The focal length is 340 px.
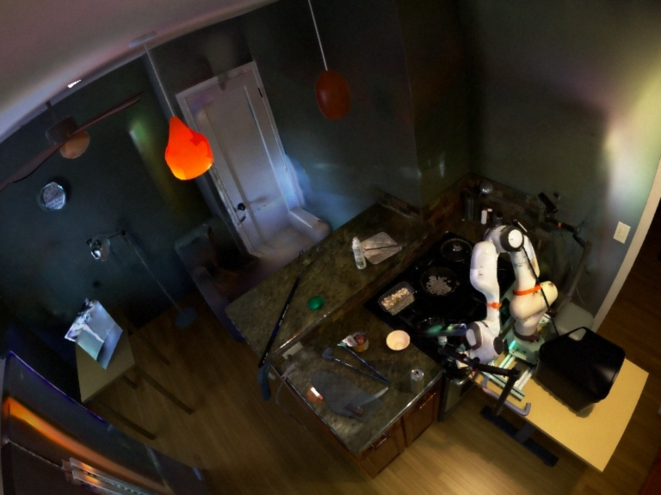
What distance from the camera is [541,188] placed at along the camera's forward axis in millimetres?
1682

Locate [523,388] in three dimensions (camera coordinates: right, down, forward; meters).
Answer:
(0.926, 0.679, 1.339)

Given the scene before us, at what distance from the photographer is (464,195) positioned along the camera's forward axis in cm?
206.8

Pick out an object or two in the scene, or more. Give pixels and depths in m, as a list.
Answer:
- black container (553, 375): 1.207 m
- frying pan (451, 276): 1.750 m
- grey oven mitt (329, 390): 1.471 m

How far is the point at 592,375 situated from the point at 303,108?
236.8 centimetres

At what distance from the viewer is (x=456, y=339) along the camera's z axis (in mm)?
1543

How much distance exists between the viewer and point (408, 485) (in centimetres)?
176.6

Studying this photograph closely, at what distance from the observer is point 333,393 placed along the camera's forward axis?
145.6cm

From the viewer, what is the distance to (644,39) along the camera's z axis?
0.761m

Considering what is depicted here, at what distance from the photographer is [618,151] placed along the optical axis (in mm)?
1165

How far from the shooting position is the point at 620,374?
3.877ft

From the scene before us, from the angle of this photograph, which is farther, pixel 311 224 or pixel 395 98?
pixel 311 224

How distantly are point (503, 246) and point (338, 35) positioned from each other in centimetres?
134.9

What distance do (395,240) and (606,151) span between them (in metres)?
1.280

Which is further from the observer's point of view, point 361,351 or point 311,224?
point 311,224

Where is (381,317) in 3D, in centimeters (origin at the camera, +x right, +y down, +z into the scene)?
(27.2, 37.2, 175.2)

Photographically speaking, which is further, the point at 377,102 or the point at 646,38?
the point at 377,102

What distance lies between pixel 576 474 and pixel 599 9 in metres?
2.619
